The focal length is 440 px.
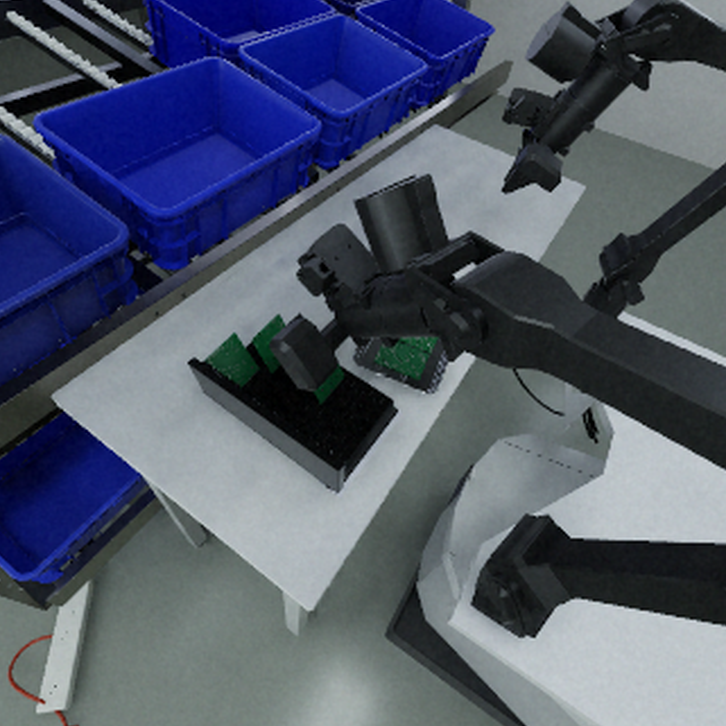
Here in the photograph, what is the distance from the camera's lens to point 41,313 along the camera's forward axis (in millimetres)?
571

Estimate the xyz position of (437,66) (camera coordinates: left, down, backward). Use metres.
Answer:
(-0.204, -0.830, -1.192)

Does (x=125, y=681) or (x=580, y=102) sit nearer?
(x=580, y=102)

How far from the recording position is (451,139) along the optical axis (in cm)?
125.5

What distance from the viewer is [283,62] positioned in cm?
105.9

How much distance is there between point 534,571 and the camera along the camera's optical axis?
414 mm

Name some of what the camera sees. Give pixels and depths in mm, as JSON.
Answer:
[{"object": "black slotted rack", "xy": [286, 410], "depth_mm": 646}]

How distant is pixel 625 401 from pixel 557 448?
34.67 inches

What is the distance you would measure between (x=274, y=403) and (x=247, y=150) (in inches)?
26.32

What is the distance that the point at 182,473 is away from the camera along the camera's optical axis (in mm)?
594

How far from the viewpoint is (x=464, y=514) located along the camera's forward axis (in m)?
0.944

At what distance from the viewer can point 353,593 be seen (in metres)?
1.319

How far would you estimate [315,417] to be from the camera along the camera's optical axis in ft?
2.110

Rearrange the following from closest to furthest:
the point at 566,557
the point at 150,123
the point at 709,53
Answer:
the point at 566,557 → the point at 709,53 → the point at 150,123

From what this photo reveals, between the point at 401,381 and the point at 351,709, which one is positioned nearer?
the point at 401,381

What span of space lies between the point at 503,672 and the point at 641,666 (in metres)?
0.512

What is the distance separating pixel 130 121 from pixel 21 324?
1.579ft

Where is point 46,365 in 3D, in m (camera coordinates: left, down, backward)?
(0.463, -0.002, -0.625)
